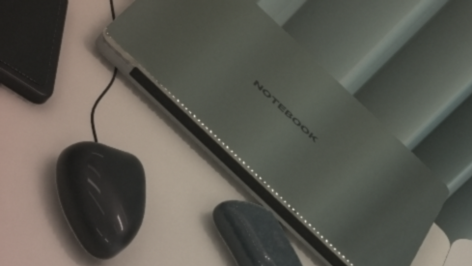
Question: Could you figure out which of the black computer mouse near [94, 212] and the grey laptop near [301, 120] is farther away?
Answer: the grey laptop

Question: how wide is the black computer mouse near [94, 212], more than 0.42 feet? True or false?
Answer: false

